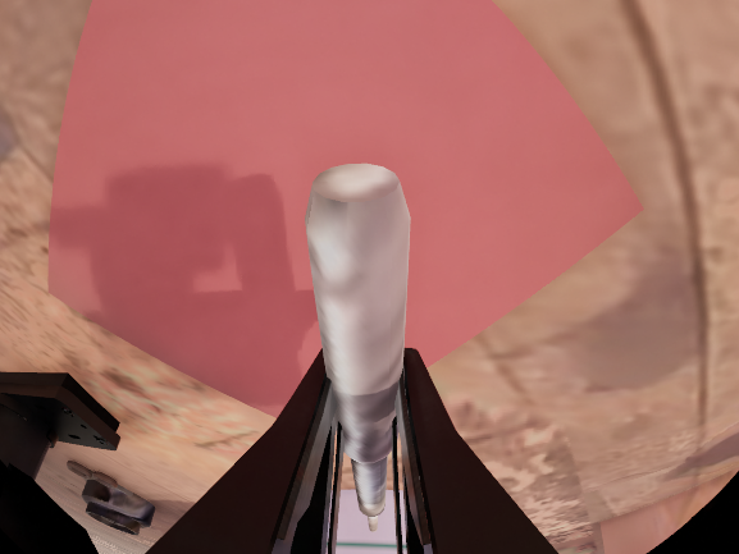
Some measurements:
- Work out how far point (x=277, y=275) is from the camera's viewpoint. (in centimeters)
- About 16.0 cm from the camera.
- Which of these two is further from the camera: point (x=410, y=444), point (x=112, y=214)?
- Point (x=112, y=214) is further.
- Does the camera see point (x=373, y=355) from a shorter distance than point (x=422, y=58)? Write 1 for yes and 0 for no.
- 1
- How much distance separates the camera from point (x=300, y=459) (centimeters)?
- Estimated at 6.7 cm.
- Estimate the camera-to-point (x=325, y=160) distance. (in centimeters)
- Looks like 12.7 cm.
